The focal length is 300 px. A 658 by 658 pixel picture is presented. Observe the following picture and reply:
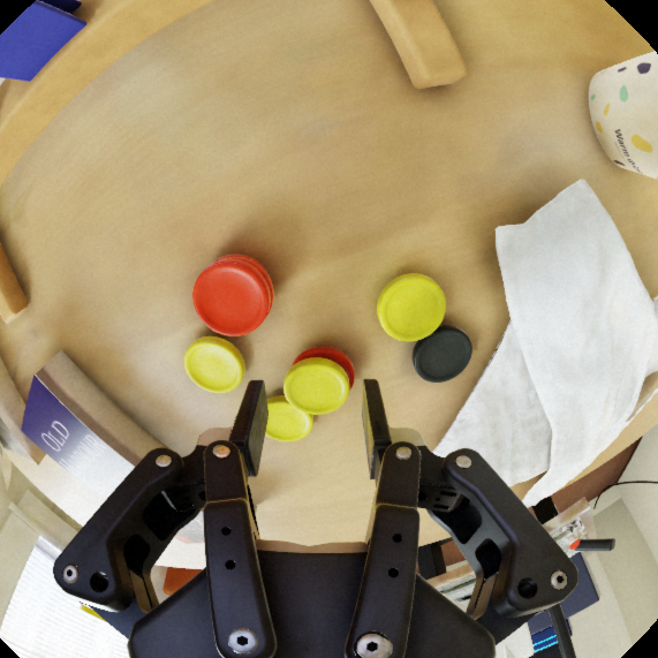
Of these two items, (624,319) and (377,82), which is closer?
(377,82)

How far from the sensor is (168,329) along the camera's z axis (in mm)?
138

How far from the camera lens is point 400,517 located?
6.2 cm

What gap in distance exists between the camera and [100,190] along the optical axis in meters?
0.104

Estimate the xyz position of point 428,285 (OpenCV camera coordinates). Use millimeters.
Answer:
(43, -19, 126)

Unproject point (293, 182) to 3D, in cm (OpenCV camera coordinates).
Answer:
(-1.4, -5.8, 11.1)

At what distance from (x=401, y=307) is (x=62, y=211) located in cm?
17.8

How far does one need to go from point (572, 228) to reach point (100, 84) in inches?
8.61

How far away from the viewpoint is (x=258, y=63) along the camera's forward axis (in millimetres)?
86

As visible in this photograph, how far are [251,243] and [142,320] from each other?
7.2 centimetres

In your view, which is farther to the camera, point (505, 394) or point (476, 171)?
point (505, 394)

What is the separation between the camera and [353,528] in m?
0.233

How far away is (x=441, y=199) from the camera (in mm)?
114

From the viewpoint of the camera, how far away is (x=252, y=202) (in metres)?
0.113

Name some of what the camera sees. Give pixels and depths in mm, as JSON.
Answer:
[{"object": "white cloth", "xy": [554, 408], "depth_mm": 144}, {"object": "purple book", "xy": [97, 424], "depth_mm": 140}, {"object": "yellow disc", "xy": [301, 385], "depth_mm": 141}, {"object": "black disc", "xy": [430, 360], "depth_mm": 144}]

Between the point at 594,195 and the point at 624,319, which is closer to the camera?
the point at 594,195

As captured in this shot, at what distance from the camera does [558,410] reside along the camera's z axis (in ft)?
0.473

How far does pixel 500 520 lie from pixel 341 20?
0.181 meters
